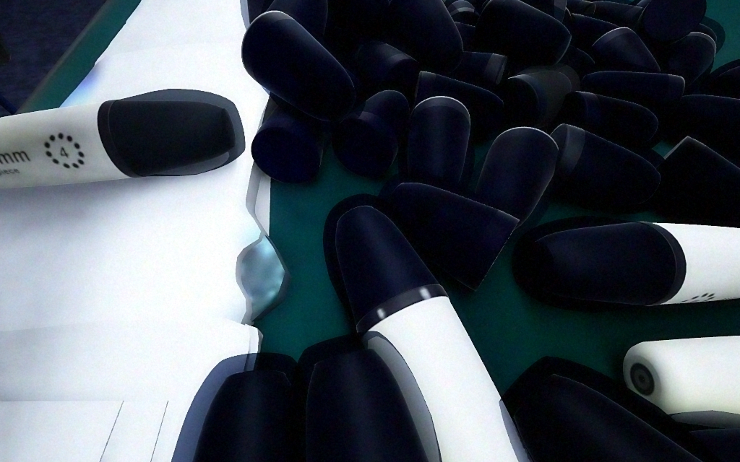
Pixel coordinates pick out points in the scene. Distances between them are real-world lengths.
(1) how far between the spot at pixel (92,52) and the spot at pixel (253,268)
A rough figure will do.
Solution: Approximately 10 inches.
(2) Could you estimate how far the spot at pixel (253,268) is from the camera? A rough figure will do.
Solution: 6 inches or so.
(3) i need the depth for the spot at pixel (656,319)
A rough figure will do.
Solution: Maybe 6 inches.
